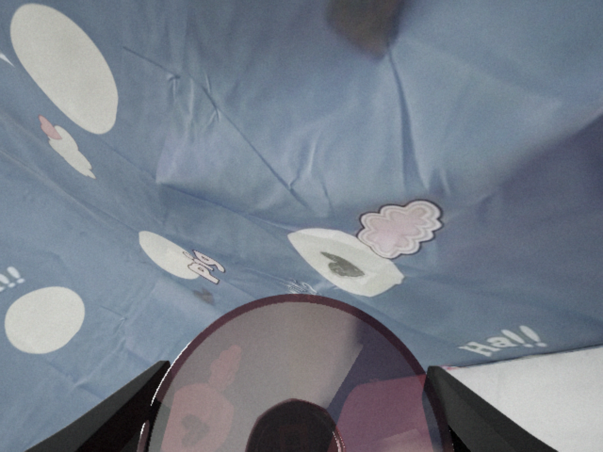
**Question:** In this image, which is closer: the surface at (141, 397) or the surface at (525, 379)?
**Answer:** the surface at (141, 397)

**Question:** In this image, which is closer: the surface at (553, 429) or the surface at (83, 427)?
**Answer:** the surface at (83, 427)

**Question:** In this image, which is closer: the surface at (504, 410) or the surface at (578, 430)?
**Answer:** the surface at (578, 430)

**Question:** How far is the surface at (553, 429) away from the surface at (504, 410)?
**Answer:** 0.060 meters

